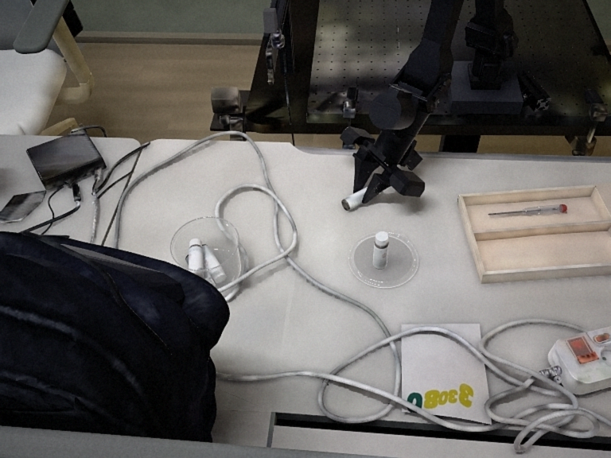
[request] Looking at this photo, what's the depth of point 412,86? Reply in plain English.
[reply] In this image, the depth of point 412,86 is roughly 0.99 m.
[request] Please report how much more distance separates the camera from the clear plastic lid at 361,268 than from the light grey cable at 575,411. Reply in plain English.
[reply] Taking the light grey cable at 575,411 as the reference, the clear plastic lid at 361,268 is farther away by 0.26 m.
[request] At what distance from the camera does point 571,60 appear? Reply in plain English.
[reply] The camera depth at point 571,60 is 1.30 m.
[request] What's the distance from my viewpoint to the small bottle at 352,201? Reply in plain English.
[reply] Seen from the camera, the small bottle at 352,201 lies at a depth of 1.07 m.
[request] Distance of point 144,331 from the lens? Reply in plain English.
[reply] Point 144,331 has a depth from the camera of 0.50 m.
